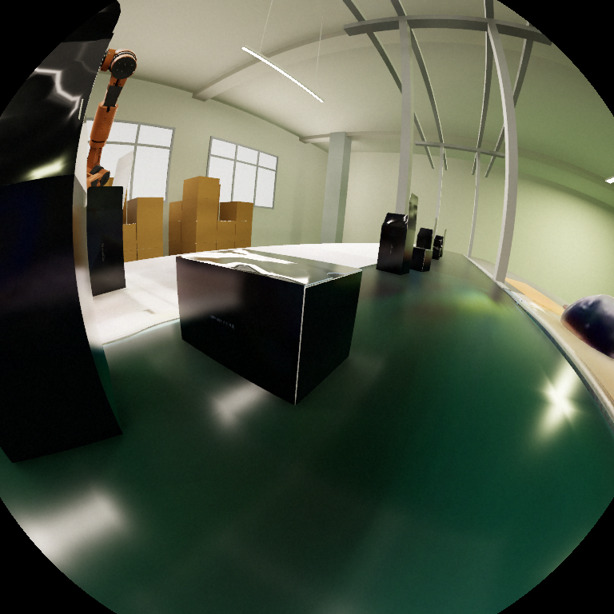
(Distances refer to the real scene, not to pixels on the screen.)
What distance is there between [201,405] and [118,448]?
53 millimetres

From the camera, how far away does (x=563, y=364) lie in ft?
0.581

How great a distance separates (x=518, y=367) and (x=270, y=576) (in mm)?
257

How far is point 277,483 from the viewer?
8.3 centimetres

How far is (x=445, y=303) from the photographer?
14.64 inches

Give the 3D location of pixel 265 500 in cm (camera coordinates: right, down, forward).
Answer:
(-1.6, 7.4, 7.4)

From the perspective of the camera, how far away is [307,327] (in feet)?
0.389

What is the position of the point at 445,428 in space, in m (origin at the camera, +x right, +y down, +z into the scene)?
(0.079, 0.069, 0.114)

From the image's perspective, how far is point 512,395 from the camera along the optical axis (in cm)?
13.8

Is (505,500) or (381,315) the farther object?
(381,315)

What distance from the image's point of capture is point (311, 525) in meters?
0.065

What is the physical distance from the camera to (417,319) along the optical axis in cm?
28.5

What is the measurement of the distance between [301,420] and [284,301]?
6.2 centimetres

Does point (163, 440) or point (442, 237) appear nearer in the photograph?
point (163, 440)

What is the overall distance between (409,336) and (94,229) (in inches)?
15.82

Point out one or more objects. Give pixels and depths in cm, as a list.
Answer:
- closed black box (289,354): 12.3 cm

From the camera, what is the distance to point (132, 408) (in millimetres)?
106
